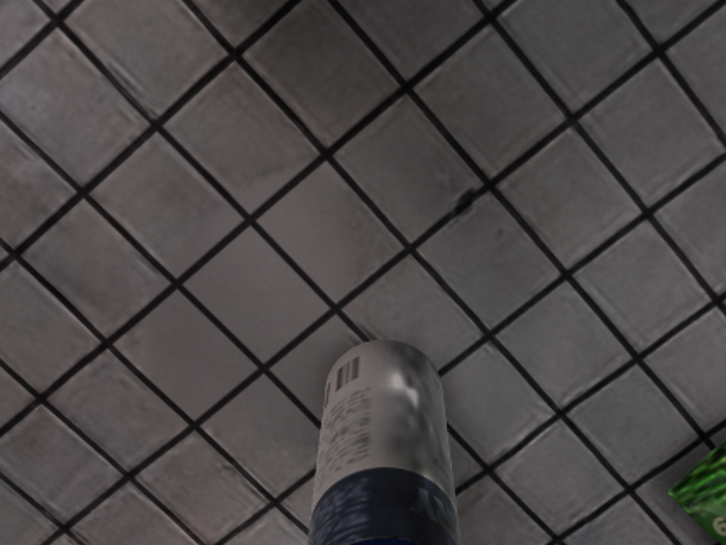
Find the distance between the tall cylindrical bottle at (368,467) and the camera. [inches] Digits only. 11.9
What's the depth to the point at (77,459) (inches)? Digits only. 16.3
What depth does the camera see the point at (693,295) at (inches)? Digits only. 15.0
